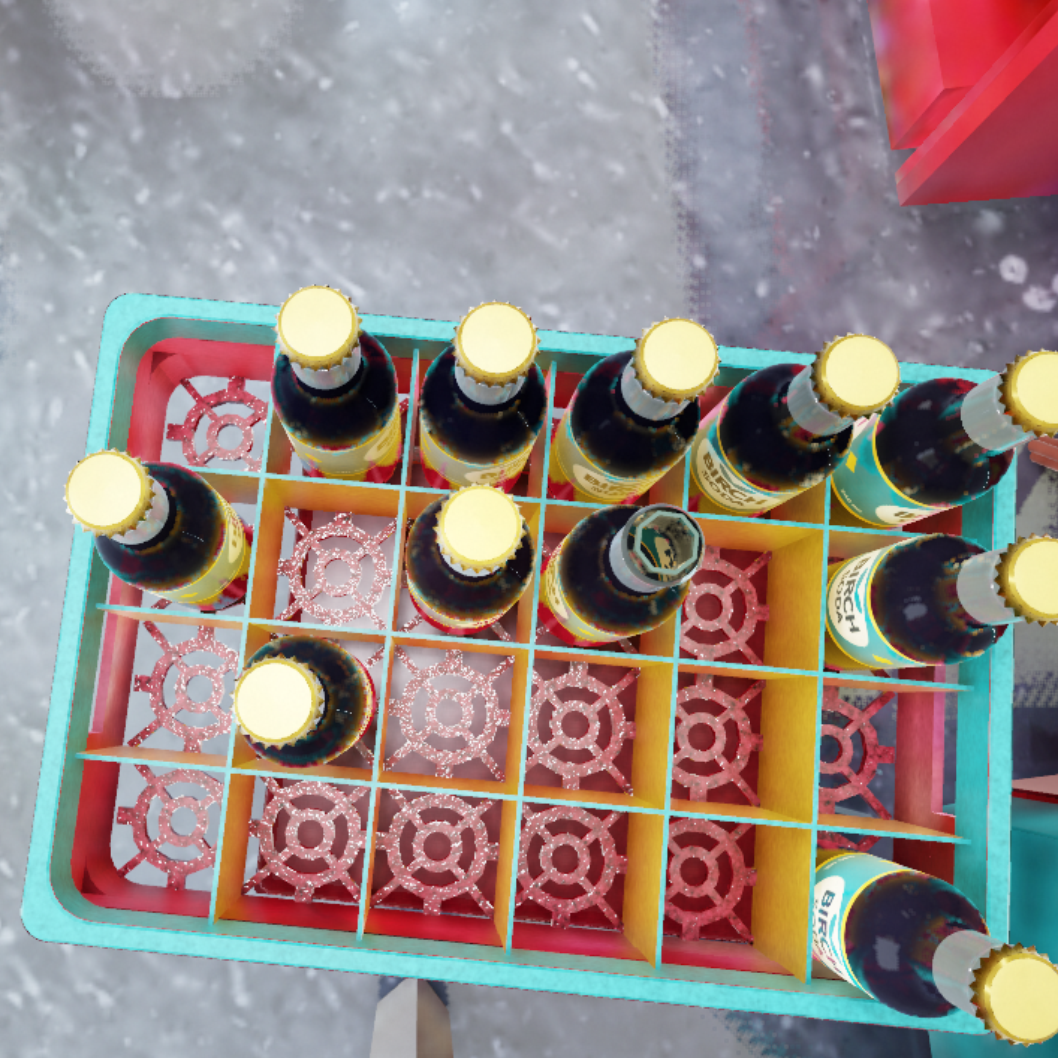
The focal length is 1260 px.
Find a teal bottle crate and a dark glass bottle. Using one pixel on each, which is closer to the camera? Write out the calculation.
Teal bottle crate: at (80, 831), depth ≈ 55.4 cm
Dark glass bottle: at (484, 548), depth ≈ 41.6 cm
Depths: 41.6 < 55.4
Answer: dark glass bottle
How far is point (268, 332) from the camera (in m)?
0.560
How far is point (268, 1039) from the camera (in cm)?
104.3
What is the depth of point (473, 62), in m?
1.188
